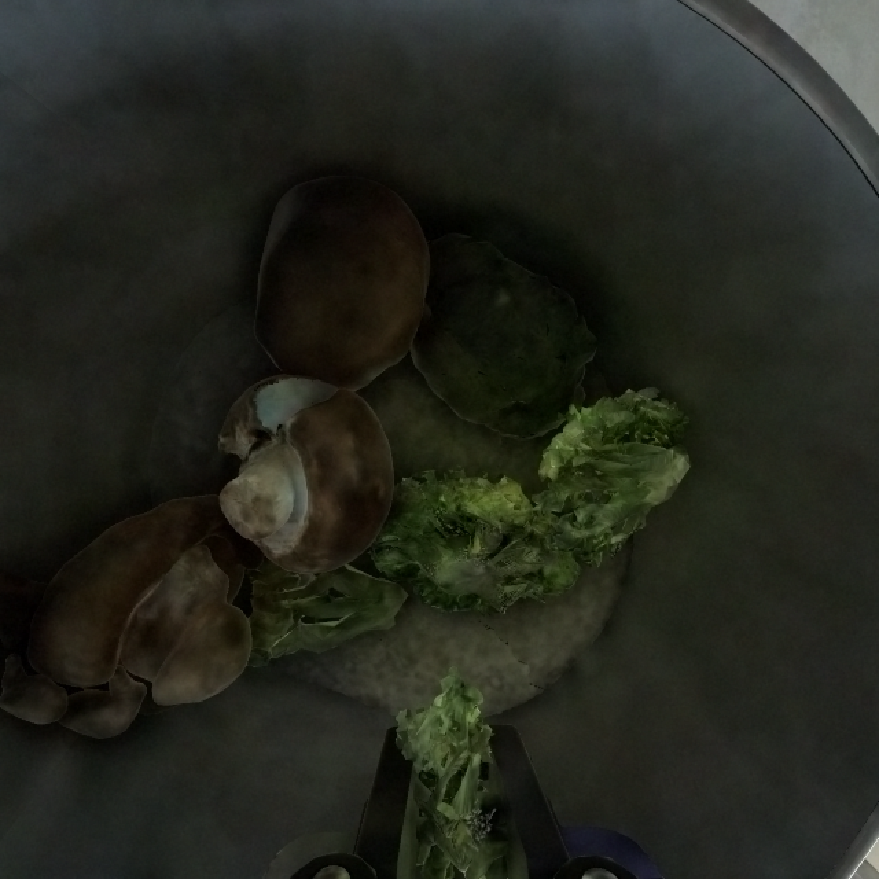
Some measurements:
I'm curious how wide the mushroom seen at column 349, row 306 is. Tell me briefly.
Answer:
Somewhere near 44 mm.
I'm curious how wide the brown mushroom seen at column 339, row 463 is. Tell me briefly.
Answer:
Somewhere near 39 mm.
